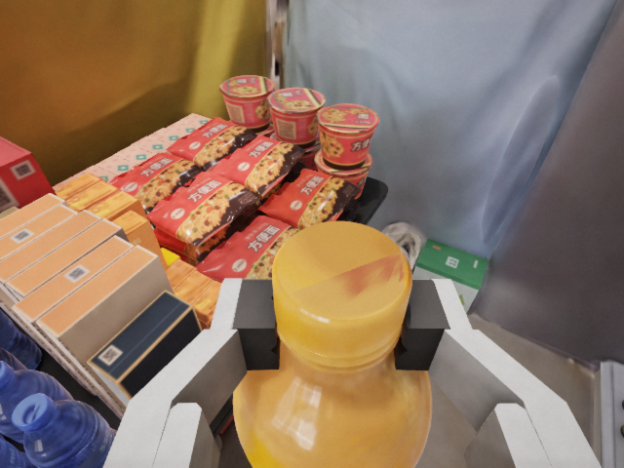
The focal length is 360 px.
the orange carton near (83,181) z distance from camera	23.2 inches.
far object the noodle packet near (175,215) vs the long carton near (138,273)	The noodle packet.
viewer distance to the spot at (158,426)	2.5 inches.
